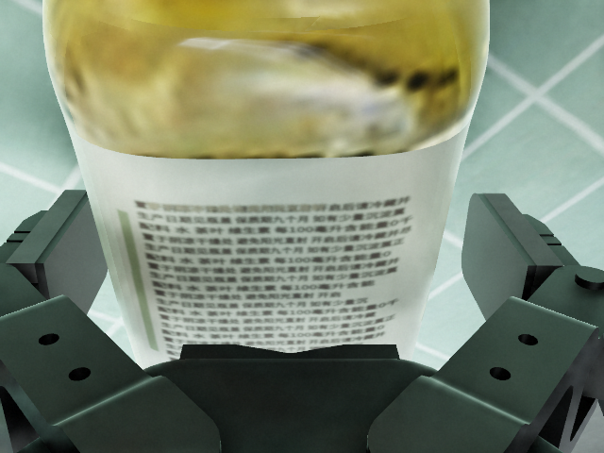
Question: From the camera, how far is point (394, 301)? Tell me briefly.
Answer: About 11.3cm.

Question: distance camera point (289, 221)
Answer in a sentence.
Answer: Its depth is about 9.5cm.

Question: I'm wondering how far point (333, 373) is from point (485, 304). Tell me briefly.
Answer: Straight line: 6.2cm.

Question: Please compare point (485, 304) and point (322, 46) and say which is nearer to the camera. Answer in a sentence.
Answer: That's point (322, 46).

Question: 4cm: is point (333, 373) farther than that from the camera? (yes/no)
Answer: yes

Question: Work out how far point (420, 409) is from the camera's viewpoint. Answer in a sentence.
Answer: The camera is 6.6cm from point (420, 409).

